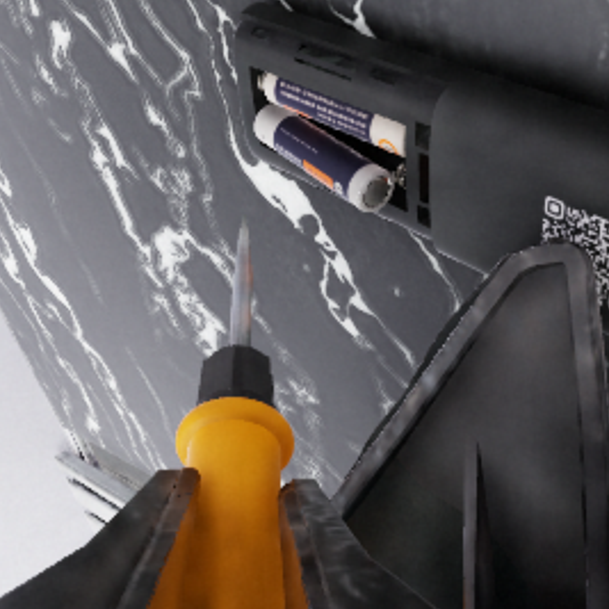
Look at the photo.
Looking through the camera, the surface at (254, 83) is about 21.8 cm away.
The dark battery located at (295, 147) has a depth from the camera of 21.2 cm.
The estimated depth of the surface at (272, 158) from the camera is 22.8 cm.
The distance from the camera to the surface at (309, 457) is 33.4 cm.
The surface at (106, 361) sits 44.5 cm from the camera.
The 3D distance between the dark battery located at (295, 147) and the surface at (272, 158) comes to 1.7 cm.
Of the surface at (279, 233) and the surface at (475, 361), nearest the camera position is the surface at (475, 361).
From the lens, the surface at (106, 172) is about 33.2 cm away.
